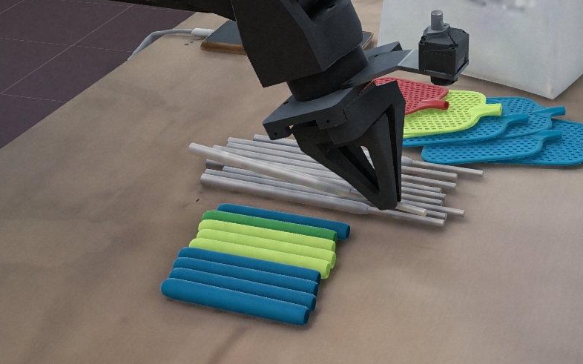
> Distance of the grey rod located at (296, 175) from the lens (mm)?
roughly 782 millimetres
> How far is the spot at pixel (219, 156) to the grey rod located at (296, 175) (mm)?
roughly 67 millimetres
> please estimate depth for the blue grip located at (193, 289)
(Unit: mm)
roughly 685 millimetres
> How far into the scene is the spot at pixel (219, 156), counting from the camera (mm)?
roughly 811 millimetres
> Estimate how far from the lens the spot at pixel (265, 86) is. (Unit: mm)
roughly 704 millimetres
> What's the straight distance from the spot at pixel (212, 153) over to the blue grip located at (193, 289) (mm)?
roughly 158 millimetres
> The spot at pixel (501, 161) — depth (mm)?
roughly 866 millimetres
